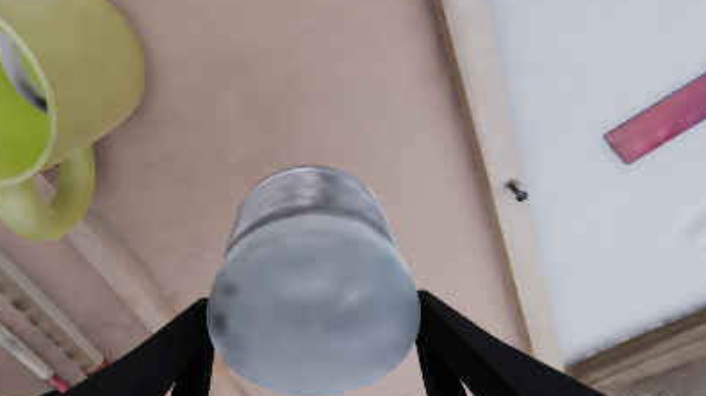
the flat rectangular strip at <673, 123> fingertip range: 10.9 inches
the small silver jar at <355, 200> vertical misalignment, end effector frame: up by 1.0 inches
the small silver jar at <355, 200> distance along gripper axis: 0.8 inches
